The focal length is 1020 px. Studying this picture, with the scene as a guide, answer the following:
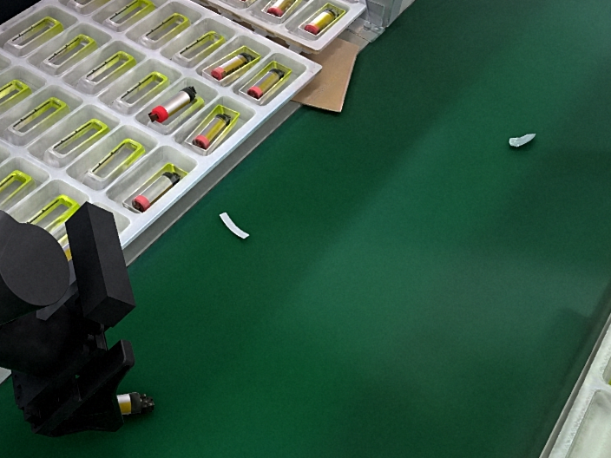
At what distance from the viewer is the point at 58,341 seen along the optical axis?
0.741 meters

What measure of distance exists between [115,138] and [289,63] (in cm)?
25.0

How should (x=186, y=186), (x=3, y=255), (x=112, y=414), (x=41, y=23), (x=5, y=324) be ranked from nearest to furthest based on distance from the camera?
(x=3, y=255) < (x=5, y=324) < (x=112, y=414) < (x=186, y=186) < (x=41, y=23)

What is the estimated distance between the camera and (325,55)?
1.261 metres

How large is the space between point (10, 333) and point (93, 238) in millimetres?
87

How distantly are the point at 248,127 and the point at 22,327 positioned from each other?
448 millimetres

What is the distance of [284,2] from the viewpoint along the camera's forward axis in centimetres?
128.6

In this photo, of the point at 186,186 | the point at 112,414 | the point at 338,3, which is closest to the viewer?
the point at 112,414

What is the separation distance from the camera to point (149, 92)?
44.22 inches

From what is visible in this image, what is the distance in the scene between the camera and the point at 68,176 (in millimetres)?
1010

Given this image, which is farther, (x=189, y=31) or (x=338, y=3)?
(x=338, y=3)

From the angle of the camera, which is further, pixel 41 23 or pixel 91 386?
pixel 41 23

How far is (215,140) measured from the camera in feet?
3.561

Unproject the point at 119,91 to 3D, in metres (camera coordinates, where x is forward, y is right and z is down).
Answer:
(1.134, -0.207, -0.153)

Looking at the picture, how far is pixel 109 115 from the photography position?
1.086m

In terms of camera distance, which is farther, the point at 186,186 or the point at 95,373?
the point at 186,186

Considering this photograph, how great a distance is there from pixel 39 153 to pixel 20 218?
96mm

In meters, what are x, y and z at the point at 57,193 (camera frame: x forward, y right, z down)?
(1.013, -0.245, -0.035)

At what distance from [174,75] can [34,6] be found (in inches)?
7.59

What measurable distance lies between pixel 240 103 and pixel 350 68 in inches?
7.14

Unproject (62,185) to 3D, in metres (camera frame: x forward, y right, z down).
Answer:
(1.007, -0.239, -0.043)

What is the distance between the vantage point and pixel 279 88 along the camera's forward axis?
1.192m

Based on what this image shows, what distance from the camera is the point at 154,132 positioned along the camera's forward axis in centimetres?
107.6
